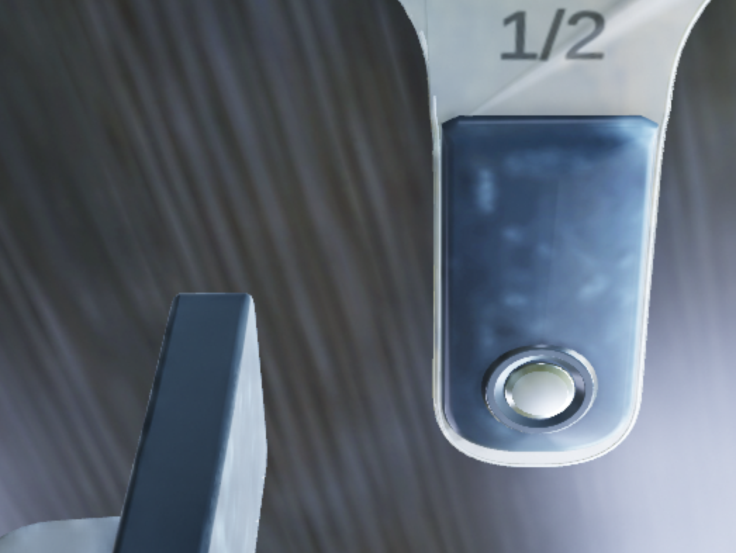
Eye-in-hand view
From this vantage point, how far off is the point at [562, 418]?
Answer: 6.9 in
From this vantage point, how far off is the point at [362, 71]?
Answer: 7.6 in
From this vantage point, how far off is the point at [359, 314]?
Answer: 8.5 in
